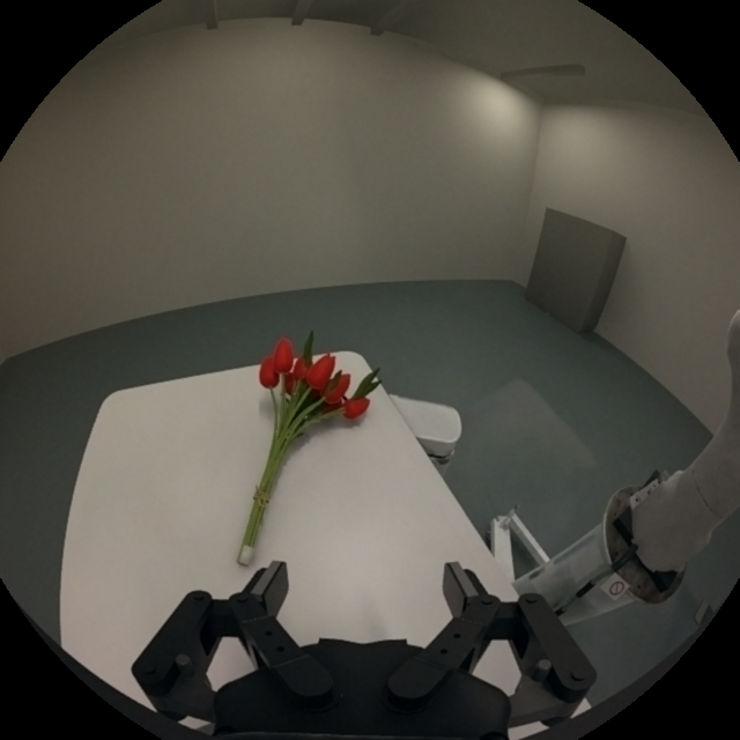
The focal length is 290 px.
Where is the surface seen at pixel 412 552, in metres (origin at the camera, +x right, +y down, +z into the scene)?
(0.050, 0.217, 0.299)

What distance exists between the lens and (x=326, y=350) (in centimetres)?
199.1

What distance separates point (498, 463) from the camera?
1.299m

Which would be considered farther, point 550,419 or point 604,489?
point 550,419

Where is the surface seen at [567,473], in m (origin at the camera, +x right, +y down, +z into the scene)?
(1.038, 0.545, 1.229)

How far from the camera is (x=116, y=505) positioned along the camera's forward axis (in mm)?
279

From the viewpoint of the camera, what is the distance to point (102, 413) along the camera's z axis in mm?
409

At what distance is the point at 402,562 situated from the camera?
288mm

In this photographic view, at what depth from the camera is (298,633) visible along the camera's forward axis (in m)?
0.210

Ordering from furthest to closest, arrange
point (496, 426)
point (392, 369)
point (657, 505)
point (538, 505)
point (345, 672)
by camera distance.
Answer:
1. point (392, 369)
2. point (496, 426)
3. point (538, 505)
4. point (657, 505)
5. point (345, 672)

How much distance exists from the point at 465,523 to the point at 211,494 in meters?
0.343

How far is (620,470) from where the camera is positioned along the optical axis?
1.212 m

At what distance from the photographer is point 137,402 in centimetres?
44.8

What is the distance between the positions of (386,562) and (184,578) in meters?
0.245

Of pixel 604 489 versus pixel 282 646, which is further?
pixel 604 489

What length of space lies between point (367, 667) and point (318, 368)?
0.361m

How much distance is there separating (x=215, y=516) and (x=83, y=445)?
1.671m
